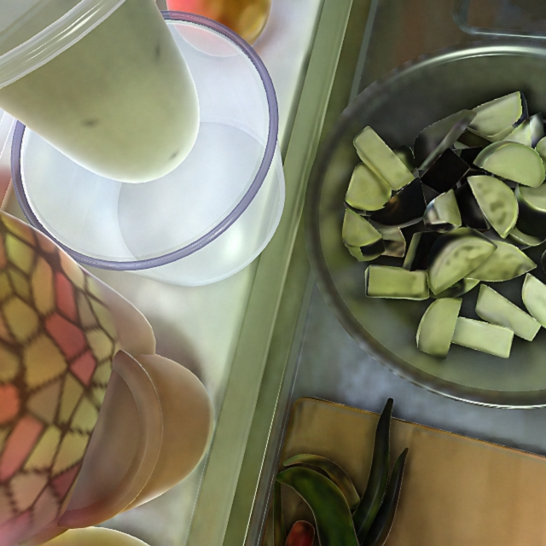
Please determine how far apart the eggplant slice at x=450, y=263 and the slim green chilli at x=367, y=515 are. Measure in cm. Answer: 18.8 cm
how far is it the big green chilli at x=322, y=496 to the thin dark chilli at x=385, y=515
Measure in cm. Answer: 4.6 cm
What's the distance from my viewpoint to the spot at x=345, y=133, in cm? Answer: 39.0 cm
Checking: how far is the spot at x=165, y=292 from my camera right now, in cm? Answer: 31.9 cm
